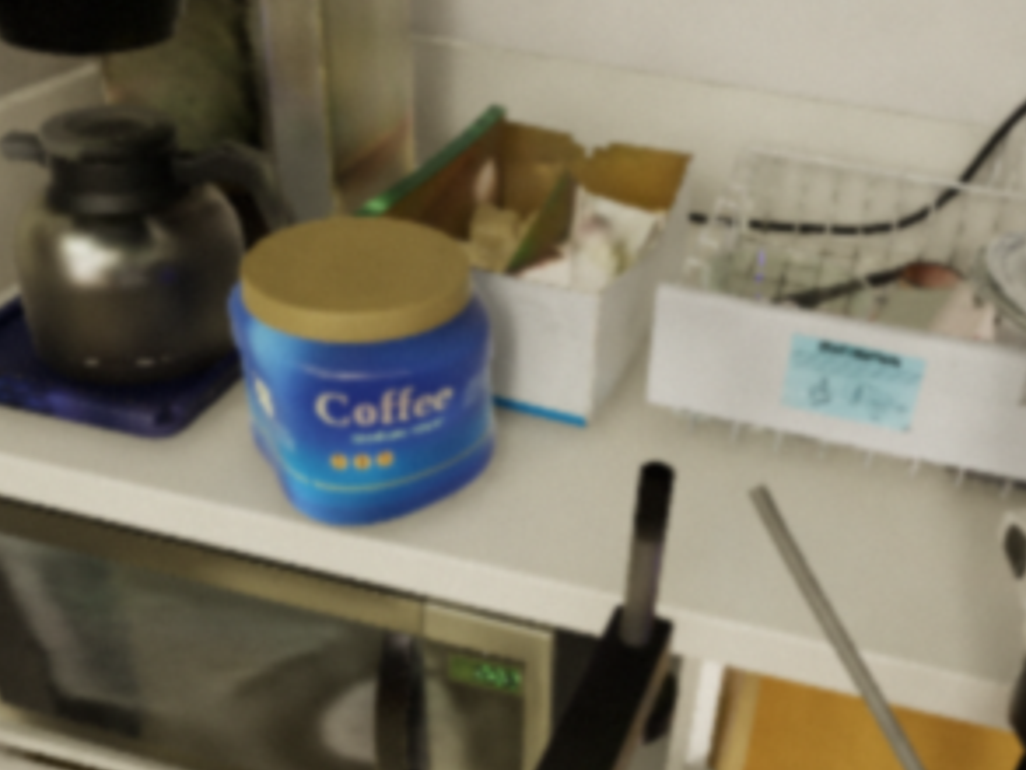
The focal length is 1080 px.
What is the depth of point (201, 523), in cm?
74.2
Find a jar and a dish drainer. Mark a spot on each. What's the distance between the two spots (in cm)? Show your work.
Jar: at (302, 411), depth ≈ 67.7 cm
Dish drainer: at (873, 404), depth ≈ 78.7 cm
Offset across the image ≈ 37.9 cm
Depth offset = 78.7 - 67.7 = 11.0 cm
Total distance = √(offset across the image² + depth offset²) = √(37.9² + 11.0²) = 39.5 cm
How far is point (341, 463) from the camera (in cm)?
69.2
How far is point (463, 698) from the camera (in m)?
0.852
